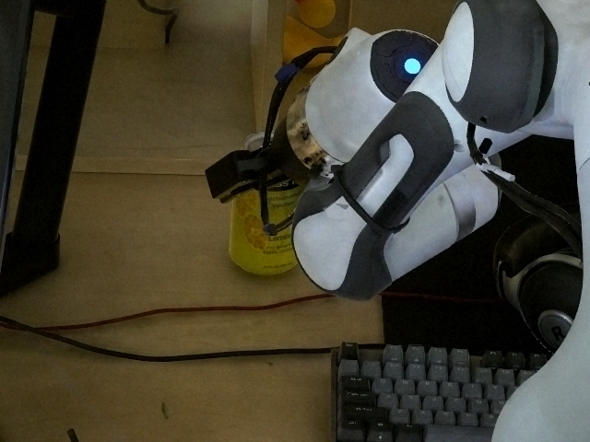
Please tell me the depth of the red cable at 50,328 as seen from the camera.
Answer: 2.44 metres
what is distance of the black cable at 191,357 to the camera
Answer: 2.42 metres
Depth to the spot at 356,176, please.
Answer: 2.14 metres
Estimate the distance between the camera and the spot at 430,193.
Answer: 2.22 metres
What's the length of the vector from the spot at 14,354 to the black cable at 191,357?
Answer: 0.15 metres
